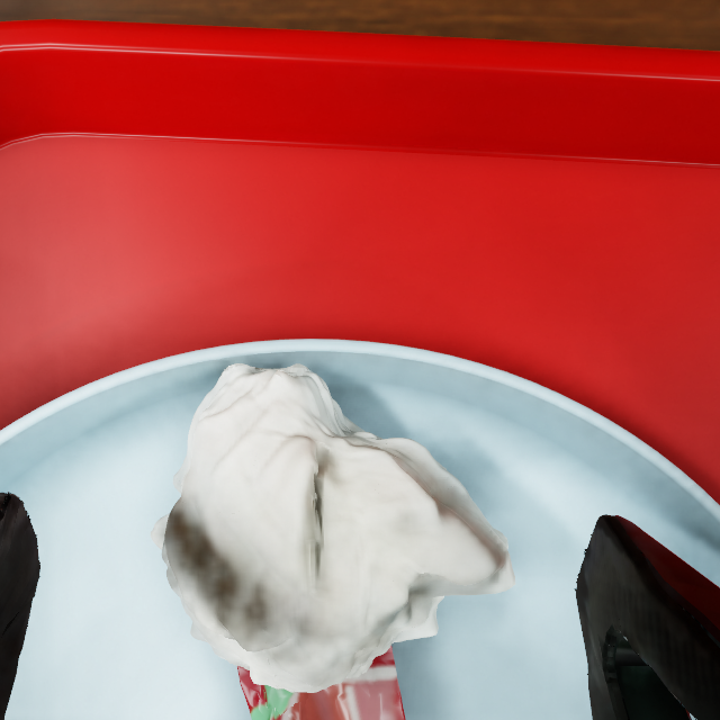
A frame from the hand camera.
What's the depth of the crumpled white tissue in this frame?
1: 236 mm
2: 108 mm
2: 108 mm
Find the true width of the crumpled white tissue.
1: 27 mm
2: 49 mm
2: 49 mm
